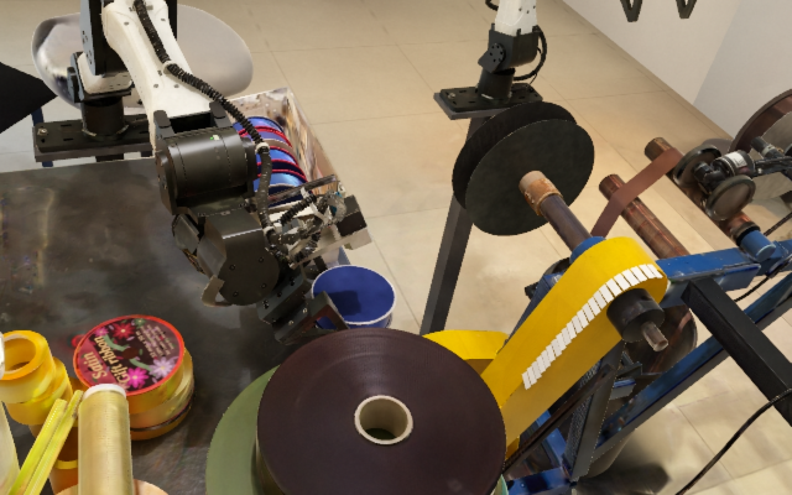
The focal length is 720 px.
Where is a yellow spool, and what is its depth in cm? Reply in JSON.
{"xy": [133, 358], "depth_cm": 67.6}
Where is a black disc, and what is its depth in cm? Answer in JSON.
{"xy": [507, 204], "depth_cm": 112.4}
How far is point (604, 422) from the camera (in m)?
1.361
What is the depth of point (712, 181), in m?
1.100
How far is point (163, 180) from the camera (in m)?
0.650
